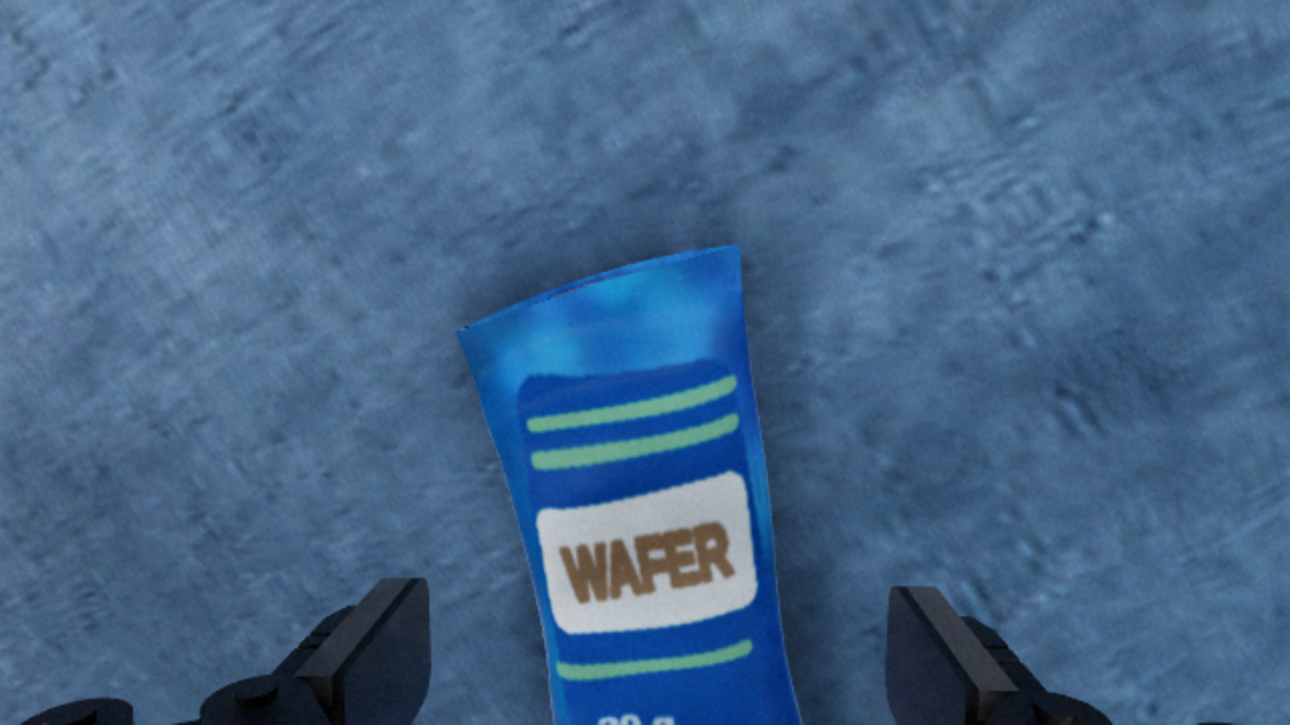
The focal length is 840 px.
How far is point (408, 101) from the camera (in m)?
0.192
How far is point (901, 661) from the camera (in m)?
0.134
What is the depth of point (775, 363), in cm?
19.6
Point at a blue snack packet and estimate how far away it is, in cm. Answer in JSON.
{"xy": [656, 585], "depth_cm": 18.0}
